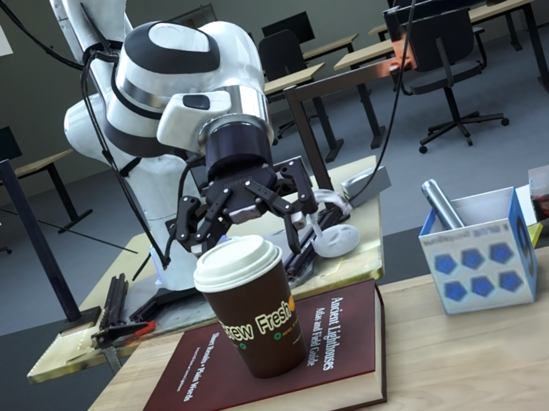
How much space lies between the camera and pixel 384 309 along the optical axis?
30.86 inches

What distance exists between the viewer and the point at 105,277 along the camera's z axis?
5.741 ft

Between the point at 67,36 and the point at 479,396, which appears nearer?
the point at 479,396

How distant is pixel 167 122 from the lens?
2.481 ft

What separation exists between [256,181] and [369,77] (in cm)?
64.8

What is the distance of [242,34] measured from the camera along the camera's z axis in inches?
33.62

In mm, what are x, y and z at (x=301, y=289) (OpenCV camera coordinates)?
(46, 147, 1192)

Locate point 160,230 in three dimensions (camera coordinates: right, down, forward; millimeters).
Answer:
(-211, 46, 1259)

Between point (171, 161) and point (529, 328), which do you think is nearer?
point (529, 328)

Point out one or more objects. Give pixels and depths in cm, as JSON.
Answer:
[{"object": "grey marker", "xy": [438, 203], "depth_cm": 74.7}, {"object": "brown coffee cup", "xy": [242, 311], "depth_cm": 61.9}]

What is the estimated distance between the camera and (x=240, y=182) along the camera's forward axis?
2.422ft

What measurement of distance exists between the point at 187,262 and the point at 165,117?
54.8cm

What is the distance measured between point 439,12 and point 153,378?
75.4 cm

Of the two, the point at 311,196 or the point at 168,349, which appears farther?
the point at 168,349

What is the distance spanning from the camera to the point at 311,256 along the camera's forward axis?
1282mm

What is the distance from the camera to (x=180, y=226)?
0.73 m

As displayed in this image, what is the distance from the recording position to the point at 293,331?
645 millimetres

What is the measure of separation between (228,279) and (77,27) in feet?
1.56
